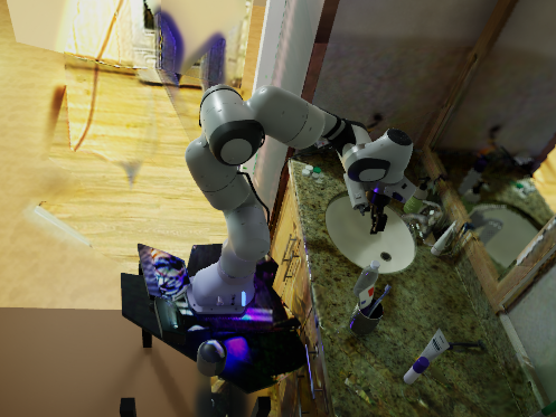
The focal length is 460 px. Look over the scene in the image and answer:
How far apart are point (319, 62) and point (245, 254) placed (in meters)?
0.844

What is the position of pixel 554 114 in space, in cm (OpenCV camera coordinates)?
(77.2, -26.1, 133.3)

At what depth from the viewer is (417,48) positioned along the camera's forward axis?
169.4 centimetres

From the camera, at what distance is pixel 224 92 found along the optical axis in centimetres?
104.8

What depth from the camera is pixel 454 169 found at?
1794 mm

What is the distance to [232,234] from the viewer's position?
47.90 inches

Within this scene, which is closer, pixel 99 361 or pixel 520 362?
pixel 520 362

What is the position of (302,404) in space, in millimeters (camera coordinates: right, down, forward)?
(86, 690, 1605)

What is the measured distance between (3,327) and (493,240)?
208.5 centimetres

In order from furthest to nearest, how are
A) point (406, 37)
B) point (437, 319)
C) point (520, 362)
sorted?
point (406, 37)
point (437, 319)
point (520, 362)

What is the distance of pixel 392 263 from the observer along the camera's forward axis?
1.876m

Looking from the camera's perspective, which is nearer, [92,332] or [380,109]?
[380,109]

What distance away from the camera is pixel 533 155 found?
140.0cm

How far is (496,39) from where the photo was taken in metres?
1.613

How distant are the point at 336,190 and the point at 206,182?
0.895 meters

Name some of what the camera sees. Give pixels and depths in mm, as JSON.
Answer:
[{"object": "silver cup", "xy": [363, 327], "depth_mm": 1368}, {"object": "white squeeze tube", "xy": [441, 344], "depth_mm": 1292}, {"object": "faucet", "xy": [425, 231], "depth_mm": 1781}]

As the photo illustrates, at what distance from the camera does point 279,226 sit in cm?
219.7

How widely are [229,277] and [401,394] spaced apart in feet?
1.948
